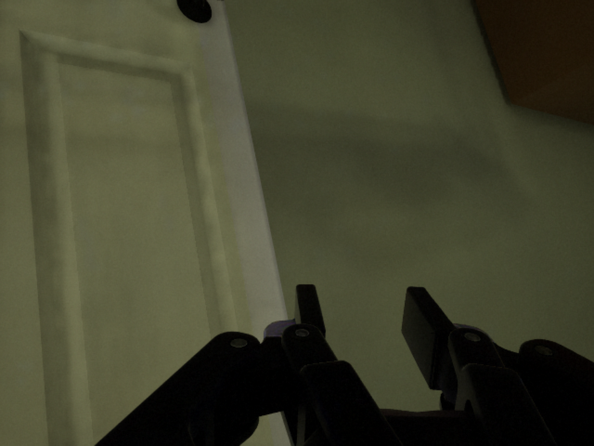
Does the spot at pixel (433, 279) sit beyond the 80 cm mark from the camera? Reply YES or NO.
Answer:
YES
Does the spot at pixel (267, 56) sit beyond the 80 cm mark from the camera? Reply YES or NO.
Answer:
YES
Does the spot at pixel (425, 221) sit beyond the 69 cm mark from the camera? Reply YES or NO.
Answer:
YES
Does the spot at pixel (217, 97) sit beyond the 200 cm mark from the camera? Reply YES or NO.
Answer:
NO
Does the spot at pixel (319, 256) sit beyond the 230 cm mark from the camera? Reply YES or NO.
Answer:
NO
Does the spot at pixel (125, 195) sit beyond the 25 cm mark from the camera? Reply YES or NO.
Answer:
YES
